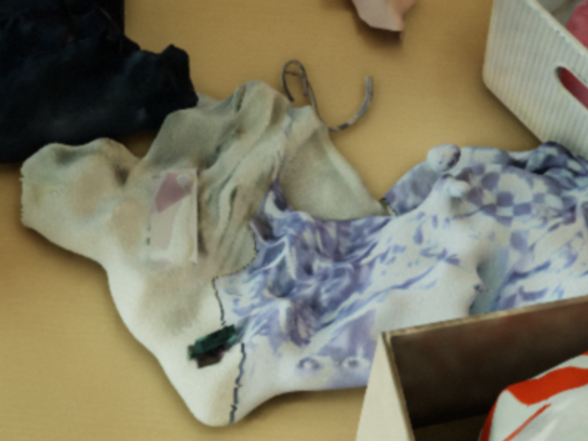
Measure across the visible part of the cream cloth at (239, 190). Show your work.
Physical span ≈ 24.7 cm
Opposite edges: (114, 303), (321, 117)
Span in the image = √((321 − 114)² + (303 − 117)²) = 278 px
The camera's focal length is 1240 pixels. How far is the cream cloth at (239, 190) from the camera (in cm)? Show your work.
Distance = focal length × physical span / span in the image = 1240 × 24.7 / 278 = 110.2 cm
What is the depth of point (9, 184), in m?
1.073
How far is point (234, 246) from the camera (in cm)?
103.6
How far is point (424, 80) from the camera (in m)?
1.144
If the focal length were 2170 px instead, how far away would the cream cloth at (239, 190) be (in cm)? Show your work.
Distance = focal length × physical span / span in the image = 2170 × 24.7 / 278 = 192.8 cm
